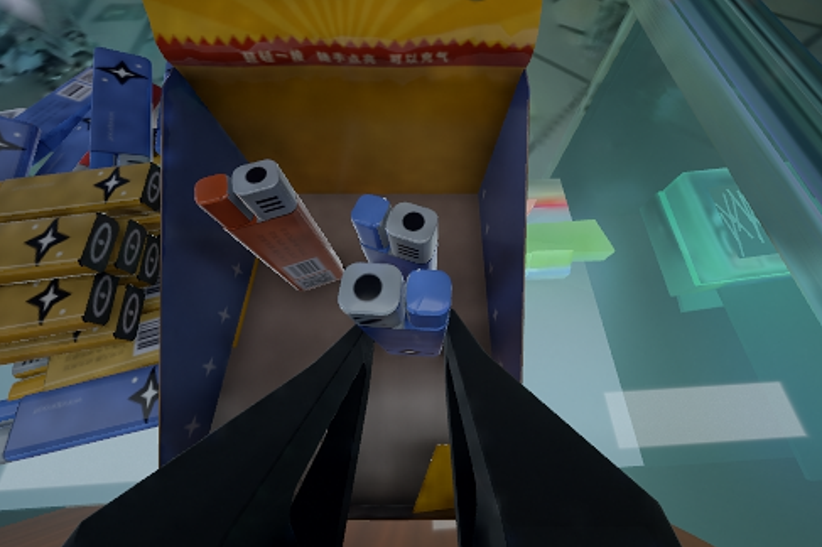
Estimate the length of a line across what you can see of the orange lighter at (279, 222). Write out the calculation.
Actual span ≈ 2.5 cm
Edge pixels: (244, 246), (305, 206)
Apparent span = √((305 - 244)² + (246 - 206)²) = 73 px
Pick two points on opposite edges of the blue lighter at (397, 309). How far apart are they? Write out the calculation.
Actual span ≈ 2.4 cm
Edge pixels: (339, 302), (448, 316)
Apparent span = √((448 - 339)² + (316 - 302)²) = 110 px
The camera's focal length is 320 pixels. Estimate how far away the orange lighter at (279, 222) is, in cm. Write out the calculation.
Depth = focal length · actual span / apparent span = 320 · 2.5 / 73 = 11.0 cm
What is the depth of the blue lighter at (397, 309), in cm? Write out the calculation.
Depth = focal length · actual span / apparent span = 320 · 2.4 / 110 = 7.0 cm
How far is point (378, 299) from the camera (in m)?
0.068
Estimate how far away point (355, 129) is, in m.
0.147
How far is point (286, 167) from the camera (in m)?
0.171
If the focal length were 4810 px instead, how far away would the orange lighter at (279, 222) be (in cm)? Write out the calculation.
Depth = focal length · actual span / apparent span = 4810 · 2.5 / 73 = 164.7 cm
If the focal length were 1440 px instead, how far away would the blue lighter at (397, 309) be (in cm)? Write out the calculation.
Depth = focal length · actual span / apparent span = 1440 · 2.4 / 110 = 31.4 cm
